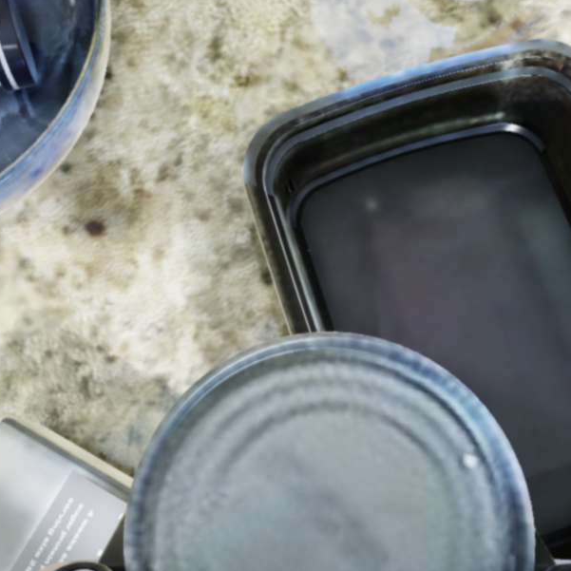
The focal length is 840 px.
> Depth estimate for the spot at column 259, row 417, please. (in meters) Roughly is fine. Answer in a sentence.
The distance between the lens and the spot at column 259, row 417 is 0.16 metres.
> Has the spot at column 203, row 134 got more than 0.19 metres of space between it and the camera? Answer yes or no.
Yes.
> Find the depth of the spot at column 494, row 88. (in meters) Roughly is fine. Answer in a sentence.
Relative to the camera, the spot at column 494, row 88 sits at a depth of 0.35 metres.
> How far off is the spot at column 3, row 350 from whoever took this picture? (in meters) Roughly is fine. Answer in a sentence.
Measured from the camera, the spot at column 3, row 350 is 0.35 metres away.
